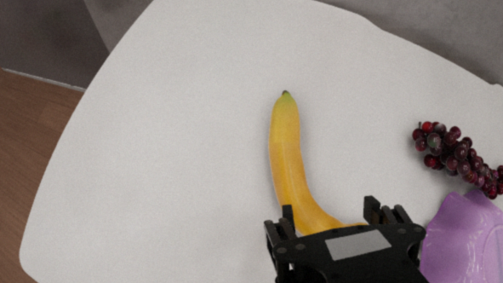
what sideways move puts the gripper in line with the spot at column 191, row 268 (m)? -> 0.13m left
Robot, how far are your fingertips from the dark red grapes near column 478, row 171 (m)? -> Around 0.27m
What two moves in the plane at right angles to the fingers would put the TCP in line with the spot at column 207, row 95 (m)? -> 0.13m left / 0.10m up
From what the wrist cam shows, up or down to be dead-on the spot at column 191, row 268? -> Down
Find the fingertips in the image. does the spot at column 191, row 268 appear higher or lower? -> Lower
